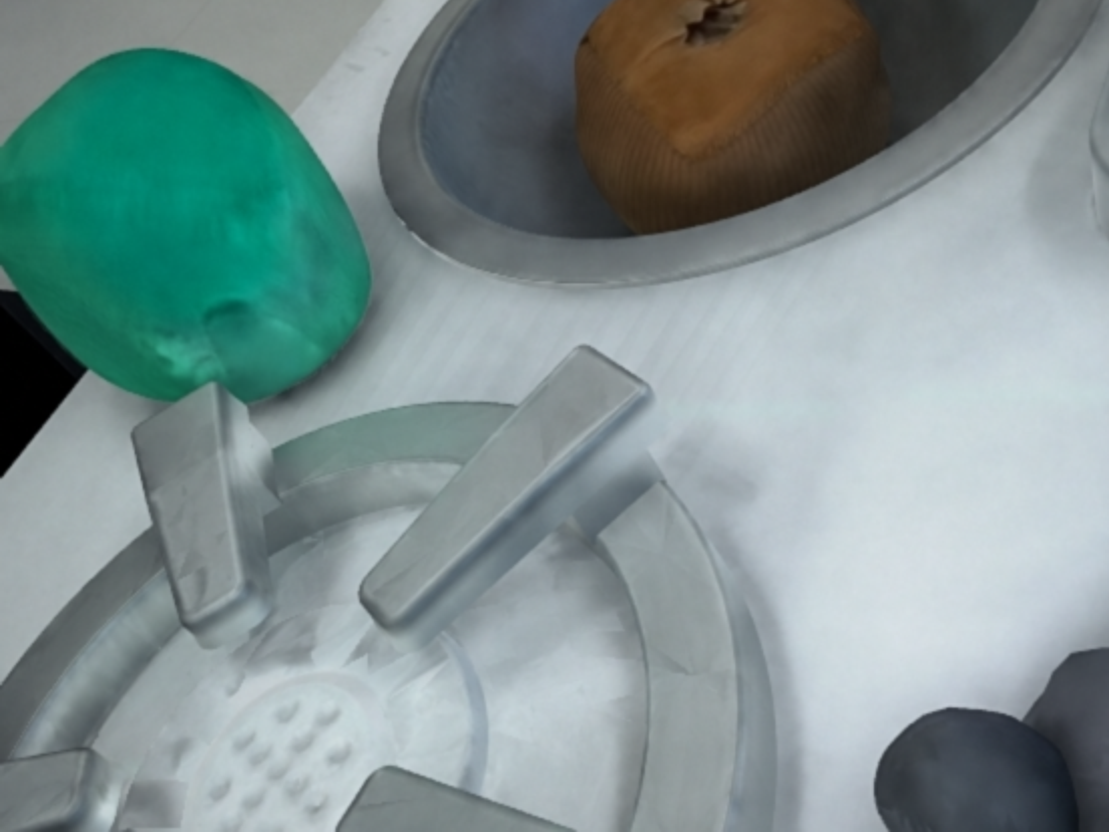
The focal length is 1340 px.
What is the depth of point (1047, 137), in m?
0.23
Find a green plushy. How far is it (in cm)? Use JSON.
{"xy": [107, 191], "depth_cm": 23.0}
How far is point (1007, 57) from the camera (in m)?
0.24
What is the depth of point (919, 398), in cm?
19.8
